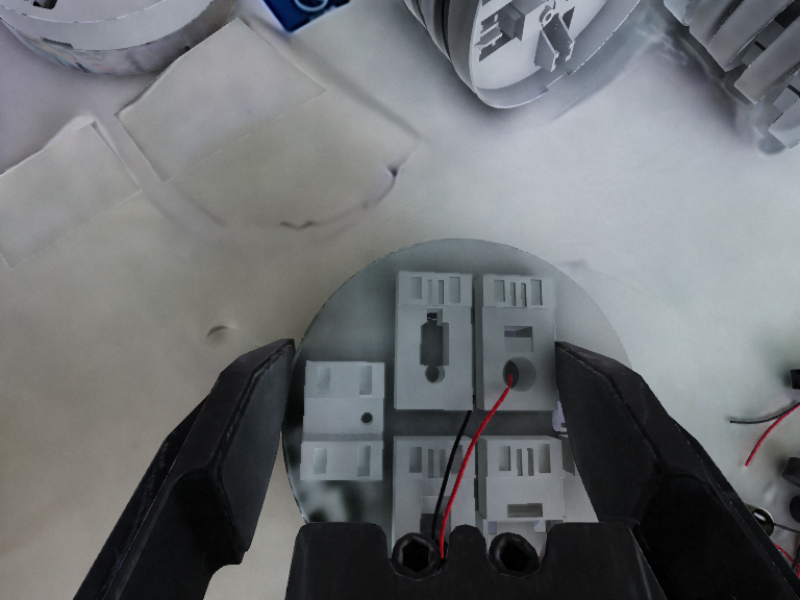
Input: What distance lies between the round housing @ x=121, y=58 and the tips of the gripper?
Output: 17.5cm
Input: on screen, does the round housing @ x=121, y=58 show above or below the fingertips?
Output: above
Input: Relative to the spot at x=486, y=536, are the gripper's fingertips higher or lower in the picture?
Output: higher
